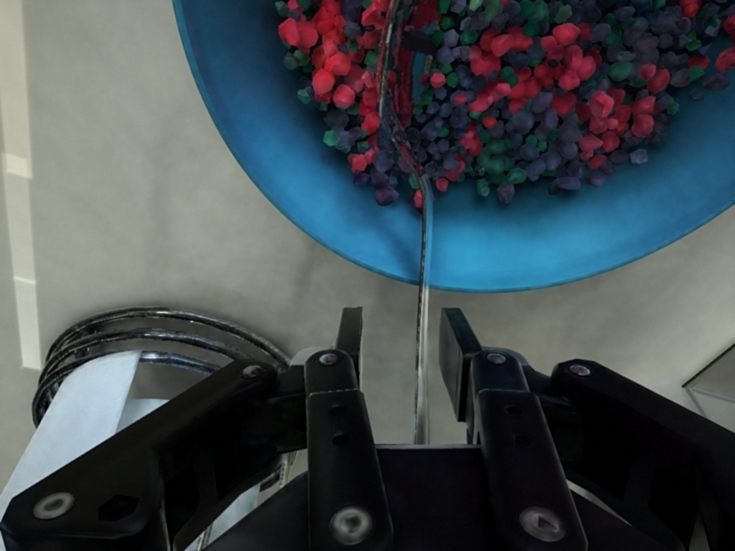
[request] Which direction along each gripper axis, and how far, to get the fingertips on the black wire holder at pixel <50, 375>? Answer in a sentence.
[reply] Using the gripper's own axes, the move from the fingertips to the black wire holder at pixel <50, 375> is 180mm left, 58mm down and 74mm forward.
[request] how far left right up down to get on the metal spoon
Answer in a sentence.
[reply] You point straight at the metal spoon after moving 5mm right and 99mm up.
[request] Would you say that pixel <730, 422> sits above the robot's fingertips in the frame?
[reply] No.
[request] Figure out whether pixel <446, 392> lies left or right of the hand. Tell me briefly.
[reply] In this image, pixel <446, 392> sits on the gripper's right.
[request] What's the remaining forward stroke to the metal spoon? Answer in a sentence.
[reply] Ignoring sideways offset, the metal spoon is ahead of the fingertips along the approach axis by 8mm.
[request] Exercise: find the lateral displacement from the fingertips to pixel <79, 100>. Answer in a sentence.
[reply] With respect to the gripper tips, the lateral displacement of pixel <79, 100> is 129mm left.
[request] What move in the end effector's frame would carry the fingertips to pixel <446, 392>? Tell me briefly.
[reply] Shift 40mm right, 97mm down and 121mm forward.
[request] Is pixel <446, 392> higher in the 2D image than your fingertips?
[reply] No.
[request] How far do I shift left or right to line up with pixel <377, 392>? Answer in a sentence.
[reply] The left/right gap between the gripper fingers and pixel <377, 392> measures 5mm left.
